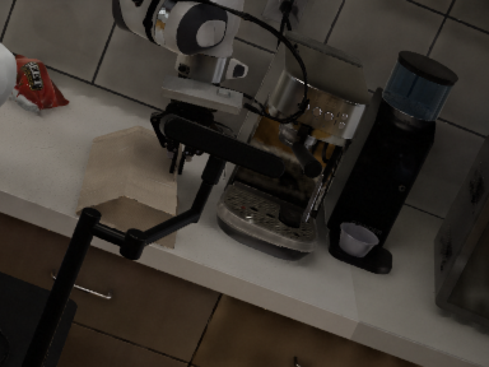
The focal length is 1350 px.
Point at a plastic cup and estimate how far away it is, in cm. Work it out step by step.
Pixel: (350, 233)
Endpoints: (341, 233), (371, 248)
Apparent size = sqrt((371 - 341)^2 + (248 - 233)^2) = 34 px
Actual size ≈ 6.1 cm
Distance from the camera = focal length * actual size / apparent size = 1350 * 6.1 / 34 = 242.2 cm
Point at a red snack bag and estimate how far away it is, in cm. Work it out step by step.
Pixel: (32, 88)
Endpoints: (12, 99), (49, 75)
Apparent size = sqrt((49 - 12)^2 + (99 - 75)^2) = 44 px
Actual size ≈ 8.2 cm
Distance from the camera = focal length * actual size / apparent size = 1350 * 8.2 / 44 = 251.6 cm
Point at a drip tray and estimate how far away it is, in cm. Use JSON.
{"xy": [278, 244], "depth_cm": 232.2}
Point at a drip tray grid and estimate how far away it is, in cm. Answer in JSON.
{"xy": [237, 196], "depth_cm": 239.8}
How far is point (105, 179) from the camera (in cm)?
227.7
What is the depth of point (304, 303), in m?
2.23
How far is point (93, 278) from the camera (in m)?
2.25
